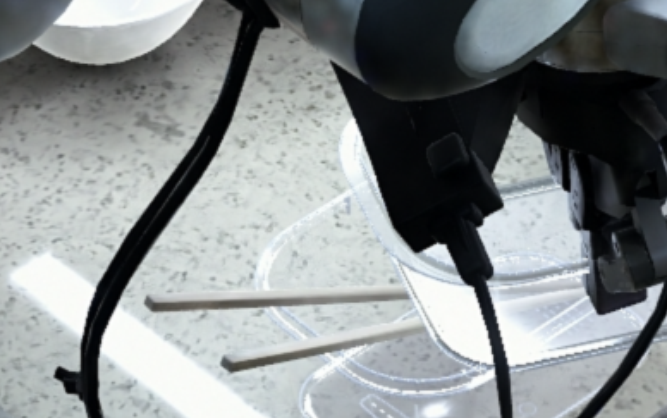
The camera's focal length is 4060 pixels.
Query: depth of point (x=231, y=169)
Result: Approx. 1.91 m
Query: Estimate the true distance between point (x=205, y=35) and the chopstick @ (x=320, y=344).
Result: Approx. 0.34 m
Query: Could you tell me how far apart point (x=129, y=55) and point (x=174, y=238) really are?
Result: Approx. 0.11 m
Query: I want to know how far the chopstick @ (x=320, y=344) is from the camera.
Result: Approx. 1.68 m
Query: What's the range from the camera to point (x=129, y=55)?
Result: Approx. 1.94 m
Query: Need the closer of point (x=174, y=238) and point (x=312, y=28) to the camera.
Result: Point (x=312, y=28)
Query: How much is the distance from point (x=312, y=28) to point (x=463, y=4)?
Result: Approx. 0.06 m
